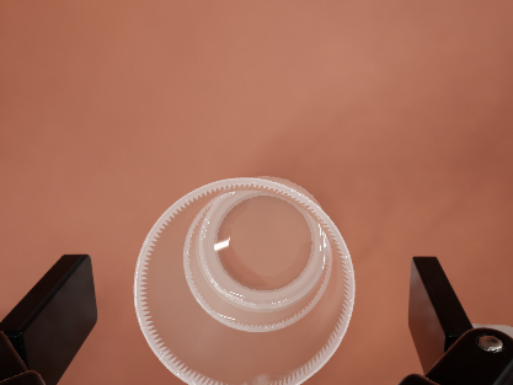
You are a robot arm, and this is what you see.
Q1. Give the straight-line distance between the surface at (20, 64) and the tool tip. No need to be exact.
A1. 0.13 metres

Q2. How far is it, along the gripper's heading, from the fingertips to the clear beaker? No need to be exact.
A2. 0.02 metres

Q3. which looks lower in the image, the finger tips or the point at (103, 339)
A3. the point at (103, 339)

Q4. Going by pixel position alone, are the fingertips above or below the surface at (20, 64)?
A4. below

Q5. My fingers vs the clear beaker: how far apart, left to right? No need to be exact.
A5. left by 0.01 metres

